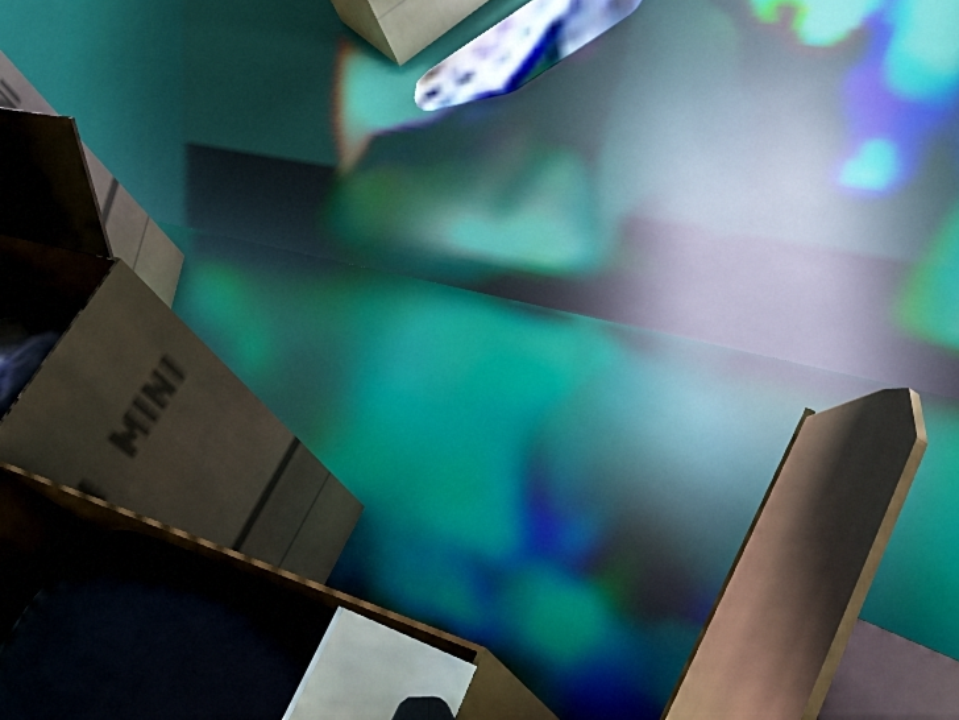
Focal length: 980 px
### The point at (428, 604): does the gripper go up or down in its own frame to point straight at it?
down

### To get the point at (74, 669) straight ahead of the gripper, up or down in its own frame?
down

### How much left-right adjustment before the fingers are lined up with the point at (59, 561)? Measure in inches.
left by 5.6

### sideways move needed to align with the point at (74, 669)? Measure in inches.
left by 4.2

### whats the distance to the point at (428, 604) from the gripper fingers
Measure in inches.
16.2

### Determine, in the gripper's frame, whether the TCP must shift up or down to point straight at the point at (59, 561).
down

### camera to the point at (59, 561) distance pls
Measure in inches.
14.2

